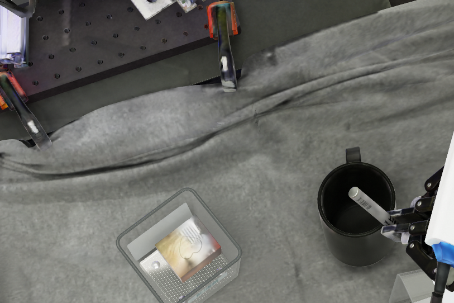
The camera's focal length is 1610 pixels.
Across, is the small block bigger than 0.1 m? Write 1 for yes and 0 for no. 0
I want to know how far the small block is from the camera. Tell me briefly. Maybe 1.72 m.
